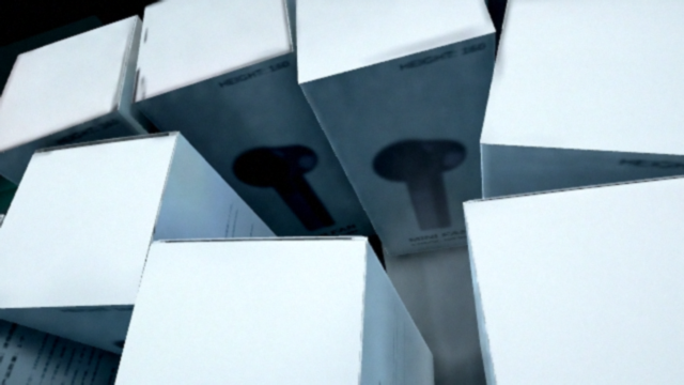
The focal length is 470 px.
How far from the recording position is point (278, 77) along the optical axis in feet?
0.641

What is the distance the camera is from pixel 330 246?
13.5cm

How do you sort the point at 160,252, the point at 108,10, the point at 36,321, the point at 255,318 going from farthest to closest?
the point at 108,10 > the point at 36,321 > the point at 160,252 > the point at 255,318

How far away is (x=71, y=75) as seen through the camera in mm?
216

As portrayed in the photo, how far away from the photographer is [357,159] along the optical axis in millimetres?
220

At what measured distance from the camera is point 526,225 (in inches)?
4.81

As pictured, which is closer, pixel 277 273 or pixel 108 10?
pixel 277 273

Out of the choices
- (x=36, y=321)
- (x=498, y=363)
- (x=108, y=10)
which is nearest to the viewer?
(x=498, y=363)

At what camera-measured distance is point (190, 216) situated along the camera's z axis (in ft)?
0.595

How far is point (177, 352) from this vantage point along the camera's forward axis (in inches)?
5.20

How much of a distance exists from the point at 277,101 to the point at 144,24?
0.078 m

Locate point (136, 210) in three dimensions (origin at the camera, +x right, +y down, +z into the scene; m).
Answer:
(-0.073, 0.006, 0.165)

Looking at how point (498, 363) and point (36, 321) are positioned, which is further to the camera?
point (36, 321)

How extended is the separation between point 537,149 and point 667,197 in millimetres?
34

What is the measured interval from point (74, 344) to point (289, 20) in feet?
0.573

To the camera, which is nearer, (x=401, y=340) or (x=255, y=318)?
(x=255, y=318)

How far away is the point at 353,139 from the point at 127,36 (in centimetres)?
11.7

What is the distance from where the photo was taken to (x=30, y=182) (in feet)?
0.618

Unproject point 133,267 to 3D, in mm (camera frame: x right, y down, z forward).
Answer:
(-69, 25, 153)

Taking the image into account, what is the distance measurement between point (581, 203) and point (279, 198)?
0.593 ft

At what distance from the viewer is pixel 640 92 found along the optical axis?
0.133 metres

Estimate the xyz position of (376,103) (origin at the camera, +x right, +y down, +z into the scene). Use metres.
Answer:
(0.014, -0.036, 0.186)

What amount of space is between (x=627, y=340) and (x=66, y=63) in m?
0.247
